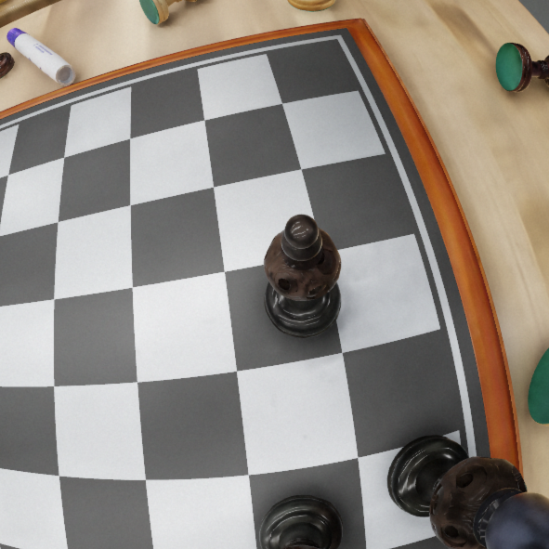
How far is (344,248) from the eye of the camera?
6.07 inches

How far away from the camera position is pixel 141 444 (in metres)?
0.135

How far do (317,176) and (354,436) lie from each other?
105mm

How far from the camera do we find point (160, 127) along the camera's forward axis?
179mm

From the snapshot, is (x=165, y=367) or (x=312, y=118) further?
(x=312, y=118)

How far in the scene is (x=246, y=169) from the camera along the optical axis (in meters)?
0.168

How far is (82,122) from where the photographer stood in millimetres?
185

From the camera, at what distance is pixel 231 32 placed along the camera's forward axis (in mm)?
226

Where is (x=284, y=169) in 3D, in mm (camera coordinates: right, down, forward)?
(5, -46, 167)

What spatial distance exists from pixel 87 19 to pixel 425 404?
1.160ft

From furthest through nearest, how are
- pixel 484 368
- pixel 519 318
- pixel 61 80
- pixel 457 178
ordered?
pixel 61 80 > pixel 457 178 > pixel 519 318 > pixel 484 368

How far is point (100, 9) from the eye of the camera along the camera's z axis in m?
0.253

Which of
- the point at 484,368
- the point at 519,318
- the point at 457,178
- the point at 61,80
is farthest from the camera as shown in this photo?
the point at 61,80

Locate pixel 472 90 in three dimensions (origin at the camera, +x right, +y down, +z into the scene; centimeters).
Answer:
(12.5, -10.5, 19.9)

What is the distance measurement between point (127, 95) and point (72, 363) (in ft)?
0.476

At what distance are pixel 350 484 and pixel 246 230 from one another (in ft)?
0.352

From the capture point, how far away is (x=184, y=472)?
0.131 metres

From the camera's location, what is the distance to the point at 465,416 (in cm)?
13.1

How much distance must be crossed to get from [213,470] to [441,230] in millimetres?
129

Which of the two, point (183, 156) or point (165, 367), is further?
point (183, 156)

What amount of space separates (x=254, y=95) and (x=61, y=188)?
0.360 ft

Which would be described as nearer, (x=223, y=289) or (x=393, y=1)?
(x=223, y=289)

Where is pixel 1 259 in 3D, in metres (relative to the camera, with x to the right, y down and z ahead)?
(-0.136, -0.004, 0.163)
